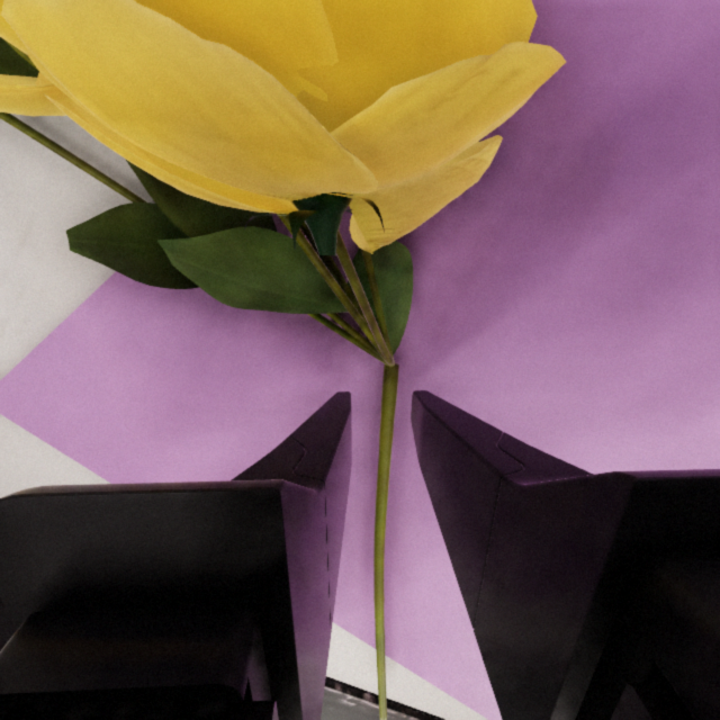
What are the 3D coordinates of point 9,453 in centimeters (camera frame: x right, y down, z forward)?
(-13.0, 3.5, 13.3)

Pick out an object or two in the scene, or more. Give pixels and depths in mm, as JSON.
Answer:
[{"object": "yellow rose stem", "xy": [209, 99], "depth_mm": 32}]

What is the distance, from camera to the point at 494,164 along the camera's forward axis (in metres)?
0.088

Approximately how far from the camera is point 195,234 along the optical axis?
0.077 metres

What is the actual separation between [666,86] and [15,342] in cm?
18.6

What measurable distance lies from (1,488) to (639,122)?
0.787 ft

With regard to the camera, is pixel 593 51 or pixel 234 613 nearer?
pixel 234 613

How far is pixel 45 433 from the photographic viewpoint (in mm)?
126

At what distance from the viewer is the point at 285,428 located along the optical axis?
128 mm

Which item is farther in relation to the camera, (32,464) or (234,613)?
(32,464)

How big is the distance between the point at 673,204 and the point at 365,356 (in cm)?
9.1

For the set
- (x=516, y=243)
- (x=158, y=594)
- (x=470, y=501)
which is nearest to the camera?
(x=158, y=594)

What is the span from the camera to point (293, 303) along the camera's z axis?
0.290 feet

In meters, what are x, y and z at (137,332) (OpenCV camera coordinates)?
(-0.067, -0.008, 0.108)

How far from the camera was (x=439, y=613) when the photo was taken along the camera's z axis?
7.70 inches

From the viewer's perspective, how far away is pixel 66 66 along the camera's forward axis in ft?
0.108

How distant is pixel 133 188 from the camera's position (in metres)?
0.090

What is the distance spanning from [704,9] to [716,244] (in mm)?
55
